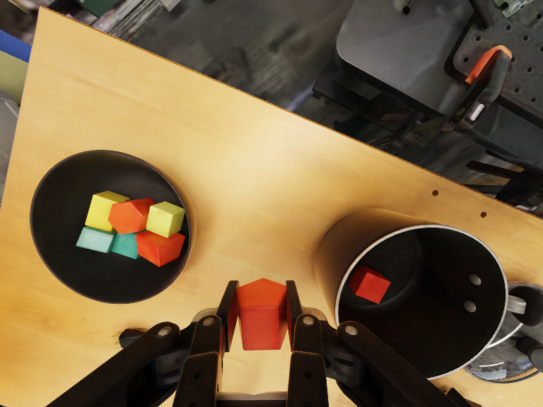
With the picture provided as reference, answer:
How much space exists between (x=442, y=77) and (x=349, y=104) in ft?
2.191

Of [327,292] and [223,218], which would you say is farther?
[223,218]

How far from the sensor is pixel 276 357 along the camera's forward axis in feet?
1.006

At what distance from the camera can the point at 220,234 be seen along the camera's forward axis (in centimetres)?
27.7

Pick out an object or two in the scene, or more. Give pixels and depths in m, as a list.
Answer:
- yellow block [161, 218]: 0.233 m
- hexagonal block [119, 215]: 0.224 m
- red block [153, 250]: 0.224 m

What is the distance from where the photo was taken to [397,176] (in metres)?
0.266

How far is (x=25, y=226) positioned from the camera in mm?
273

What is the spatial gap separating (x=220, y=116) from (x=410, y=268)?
343 mm

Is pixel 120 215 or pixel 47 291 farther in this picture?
pixel 47 291

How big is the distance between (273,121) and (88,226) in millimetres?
263

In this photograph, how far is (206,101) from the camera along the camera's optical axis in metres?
0.250

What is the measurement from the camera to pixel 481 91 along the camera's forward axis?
8.20 inches

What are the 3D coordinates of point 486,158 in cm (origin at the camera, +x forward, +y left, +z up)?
(98.6, -110.1, 23.0)

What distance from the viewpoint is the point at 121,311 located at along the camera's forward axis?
0.293 m

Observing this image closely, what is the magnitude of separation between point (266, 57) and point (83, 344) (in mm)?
1131

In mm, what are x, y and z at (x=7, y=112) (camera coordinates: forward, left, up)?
(762, 1048, 360)

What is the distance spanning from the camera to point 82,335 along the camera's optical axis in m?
0.299

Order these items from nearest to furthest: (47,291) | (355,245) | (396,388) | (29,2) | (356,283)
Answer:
(396,388)
(355,245)
(356,283)
(47,291)
(29,2)
